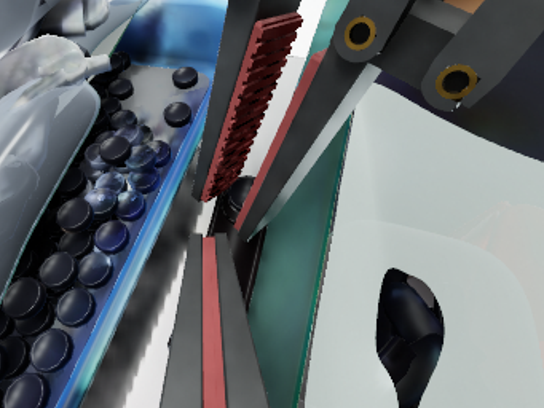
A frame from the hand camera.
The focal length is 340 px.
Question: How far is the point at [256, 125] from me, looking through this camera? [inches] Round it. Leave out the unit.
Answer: 5

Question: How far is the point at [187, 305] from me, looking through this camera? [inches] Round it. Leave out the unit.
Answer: 4

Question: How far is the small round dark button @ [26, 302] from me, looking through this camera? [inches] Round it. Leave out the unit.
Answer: 4

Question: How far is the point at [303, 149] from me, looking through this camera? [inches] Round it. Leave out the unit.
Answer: 4

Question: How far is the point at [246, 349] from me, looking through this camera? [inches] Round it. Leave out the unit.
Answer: 3

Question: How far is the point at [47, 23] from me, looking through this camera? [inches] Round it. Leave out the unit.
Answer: 6

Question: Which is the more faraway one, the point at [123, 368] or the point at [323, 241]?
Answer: point at [323, 241]

